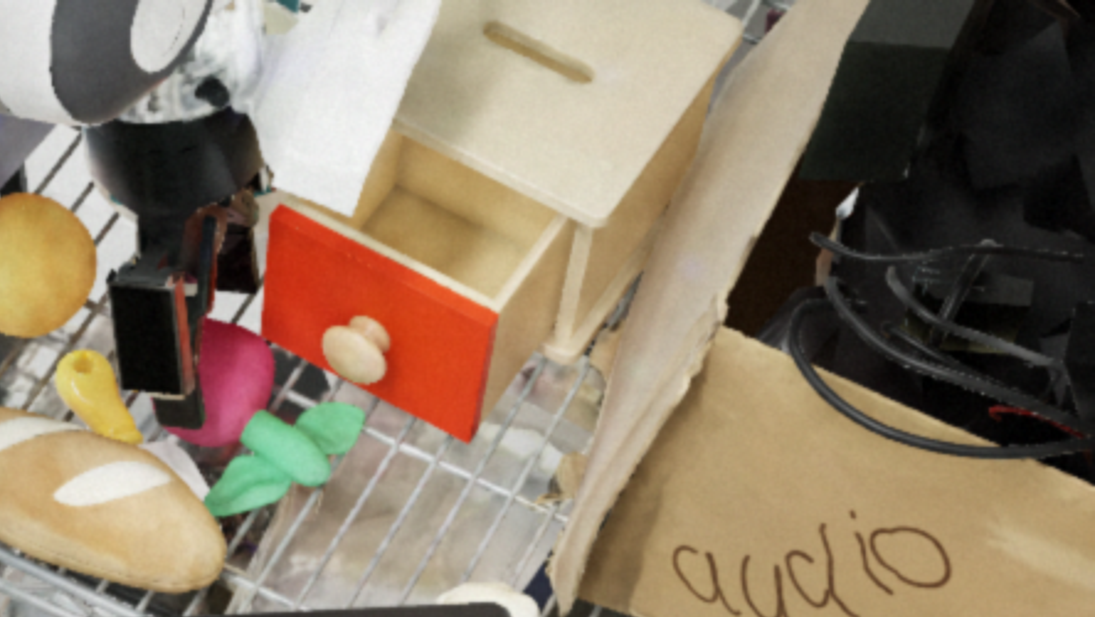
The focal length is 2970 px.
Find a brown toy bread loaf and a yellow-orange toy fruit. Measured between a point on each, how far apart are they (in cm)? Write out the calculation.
Brown toy bread loaf: at (151, 539), depth ≈ 129.1 cm
Yellow-orange toy fruit: at (23, 280), depth ≈ 135.7 cm
Difference in the image plane ≈ 13.4 cm
Depth difference = 135.7 − 129.1 = 6.6 cm
Straight-line distance = √(difference in the image plane² + depth difference²) = √(13.4² + 6.6²) = 14.9 cm
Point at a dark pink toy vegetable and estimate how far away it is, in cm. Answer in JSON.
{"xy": [235, 364], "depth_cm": 135.8}
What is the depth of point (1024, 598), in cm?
121.4
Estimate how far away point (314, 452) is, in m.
1.358
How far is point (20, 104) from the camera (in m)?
1.100
